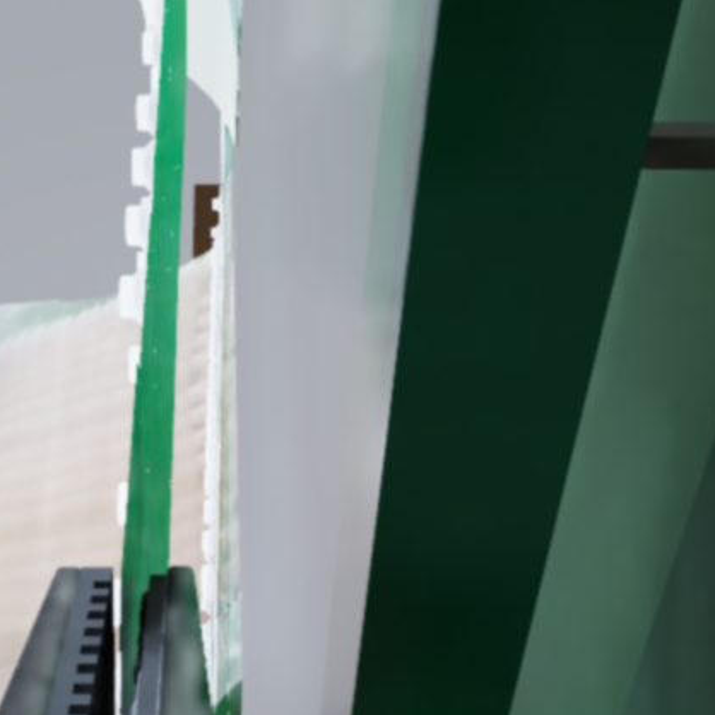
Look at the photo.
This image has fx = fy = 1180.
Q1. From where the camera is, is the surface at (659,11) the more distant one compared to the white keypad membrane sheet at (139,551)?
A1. no

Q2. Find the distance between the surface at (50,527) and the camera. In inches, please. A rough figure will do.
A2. 27 in

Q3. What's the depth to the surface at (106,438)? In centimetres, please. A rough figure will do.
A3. 75 cm

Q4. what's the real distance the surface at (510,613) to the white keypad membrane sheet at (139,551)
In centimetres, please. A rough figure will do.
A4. 6 cm

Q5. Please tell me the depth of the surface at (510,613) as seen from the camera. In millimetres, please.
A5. 180 mm

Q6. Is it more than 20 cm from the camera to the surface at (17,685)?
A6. no

